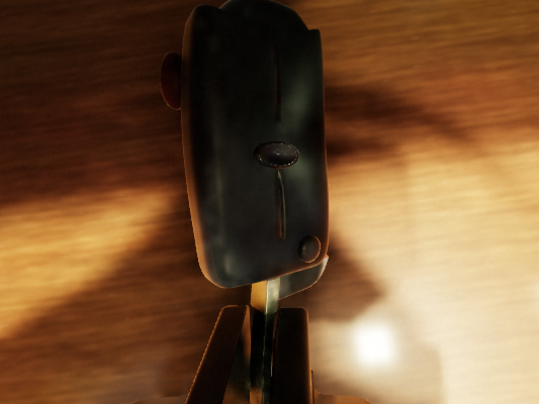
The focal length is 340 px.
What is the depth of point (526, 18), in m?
0.101
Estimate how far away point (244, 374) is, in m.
0.074
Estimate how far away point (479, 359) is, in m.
0.092
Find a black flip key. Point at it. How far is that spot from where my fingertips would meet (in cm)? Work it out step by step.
Where the fingertips would meet: pixel (264, 340), depth ~ 8.7 cm
Black flip key: pixel (267, 209), depth ~ 7.0 cm
Ahead = object depth - fingertip depth = 7.0 - 8.7 = -1.7 cm
Right of the fingertips ~ 0.2 cm
Down from the fingertips ~ -3.3 cm
Straight-line distance = sqrt(ahead**2 + right**2 + down**2) = sqrt((-1.7)**2 + 0.2**2 + (-3.3)**2) = 3.7 cm
